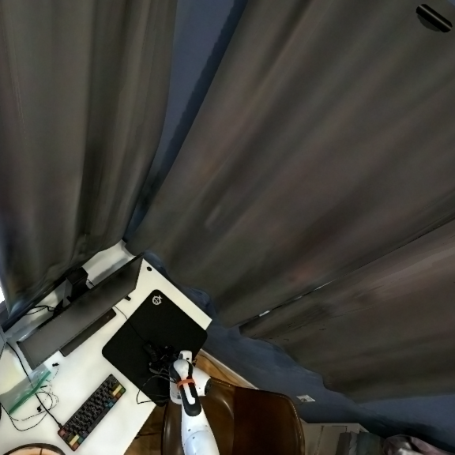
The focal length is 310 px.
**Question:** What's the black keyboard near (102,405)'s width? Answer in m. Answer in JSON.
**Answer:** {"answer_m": 0.10}

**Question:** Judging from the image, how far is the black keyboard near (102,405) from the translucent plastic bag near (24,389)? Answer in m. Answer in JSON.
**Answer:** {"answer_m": 0.33}

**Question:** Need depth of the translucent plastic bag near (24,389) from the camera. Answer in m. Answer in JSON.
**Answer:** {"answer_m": 1.29}

